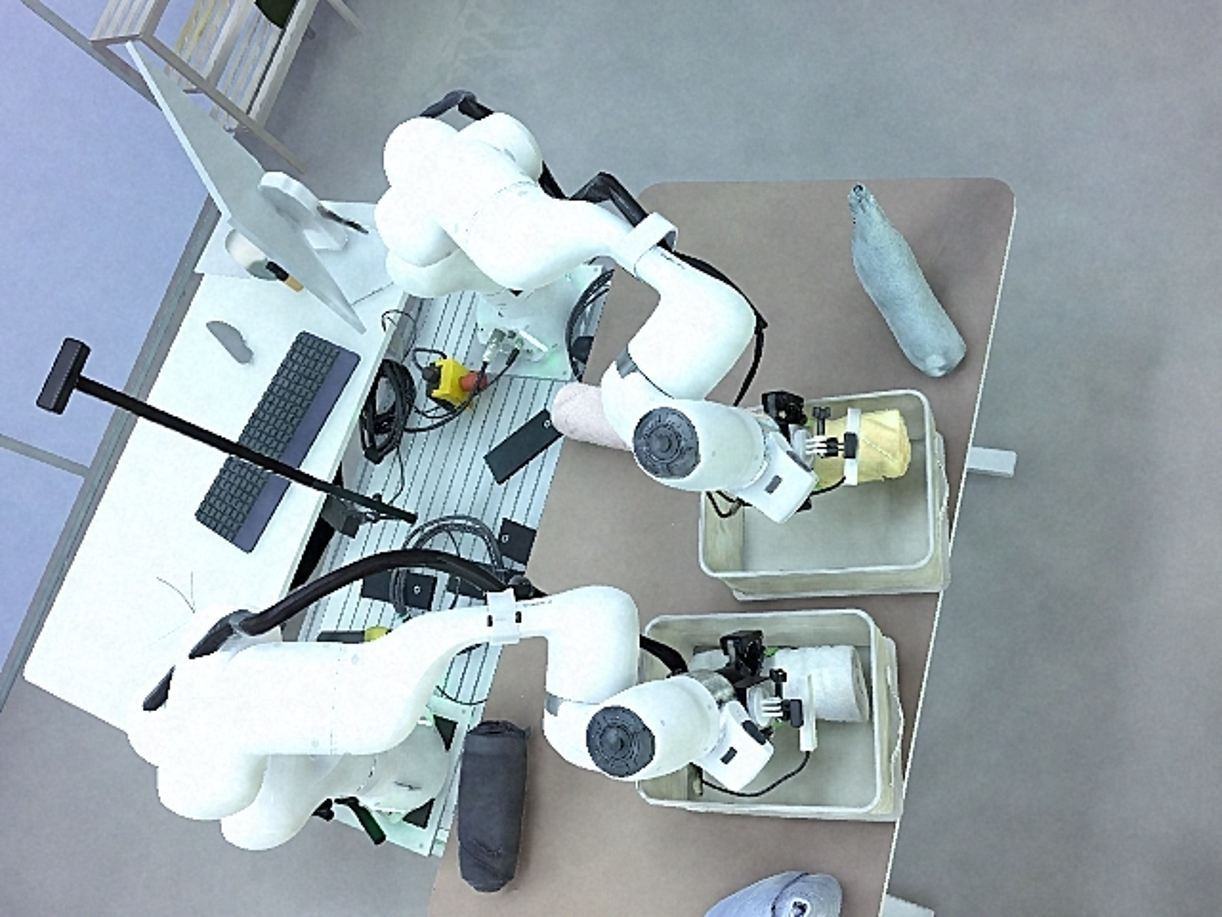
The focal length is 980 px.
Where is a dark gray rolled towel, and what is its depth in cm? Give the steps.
Pixel: (501, 803)
Edges: (456, 803), (524, 808)
Apparent size = sqrt((524 - 456)**2 + (808 - 803)**2) = 68 px
True size ~ 9.2 cm
Depth = focal length * true size / apparent size = 980 * 9.2 / 68 = 132.6 cm
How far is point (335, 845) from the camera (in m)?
2.540
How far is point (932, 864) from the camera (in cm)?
192.1
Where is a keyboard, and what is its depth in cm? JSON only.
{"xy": [287, 415], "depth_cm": 191.4}
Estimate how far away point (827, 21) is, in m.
2.752
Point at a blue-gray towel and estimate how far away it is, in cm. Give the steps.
Pixel: (873, 249)
Edges: (849, 203), (946, 372)
Apparent size = sqrt((946 - 849)**2 + (372 - 203)**2) = 195 px
True size ~ 25.6 cm
Depth = focal length * true size / apparent size = 980 * 25.6 / 195 = 128.7 cm
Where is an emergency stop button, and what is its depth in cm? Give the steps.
Pixel: (442, 383)
Edges: (435, 402), (456, 361)
Apparent size = sqrt((456 - 435)**2 + (402 - 361)**2) = 46 px
True size ~ 8.6 cm
Depth = focal length * true size / apparent size = 980 * 8.6 / 46 = 183.2 cm
